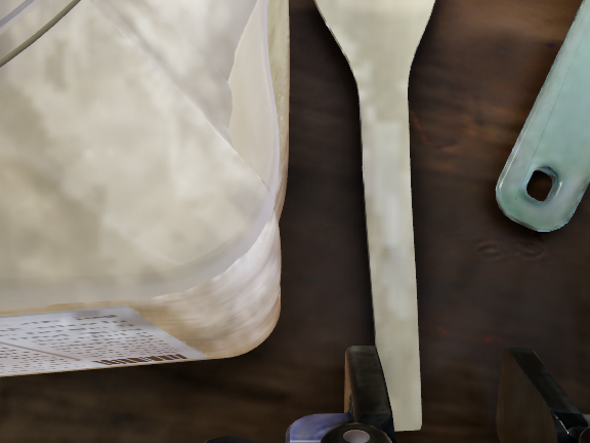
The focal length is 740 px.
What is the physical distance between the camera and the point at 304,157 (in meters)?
0.198

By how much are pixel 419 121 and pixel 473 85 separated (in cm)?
1.9

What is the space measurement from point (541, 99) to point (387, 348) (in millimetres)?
75

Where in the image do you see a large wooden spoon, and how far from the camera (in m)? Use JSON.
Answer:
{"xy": [384, 39], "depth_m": 0.201}

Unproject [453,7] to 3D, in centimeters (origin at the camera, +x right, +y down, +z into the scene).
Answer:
(4.5, -6.1, 21.0)

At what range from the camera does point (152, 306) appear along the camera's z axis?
0.084 m

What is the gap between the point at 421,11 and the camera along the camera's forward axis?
203mm

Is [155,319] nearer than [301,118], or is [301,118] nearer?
[155,319]

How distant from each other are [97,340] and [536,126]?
12.6 centimetres

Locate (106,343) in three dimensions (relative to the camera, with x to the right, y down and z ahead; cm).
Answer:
(-2.9, 1.9, 11.6)

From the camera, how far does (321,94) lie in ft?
0.665

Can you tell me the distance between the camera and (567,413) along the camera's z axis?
131mm

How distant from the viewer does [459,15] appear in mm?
209

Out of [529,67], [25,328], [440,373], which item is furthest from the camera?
[529,67]

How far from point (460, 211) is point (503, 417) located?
5.7 centimetres

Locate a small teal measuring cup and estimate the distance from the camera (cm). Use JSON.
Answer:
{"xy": [575, 88], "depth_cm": 18.7}

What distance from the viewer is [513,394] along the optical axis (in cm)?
15.4

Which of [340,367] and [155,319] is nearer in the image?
[155,319]

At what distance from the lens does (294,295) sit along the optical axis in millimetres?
189
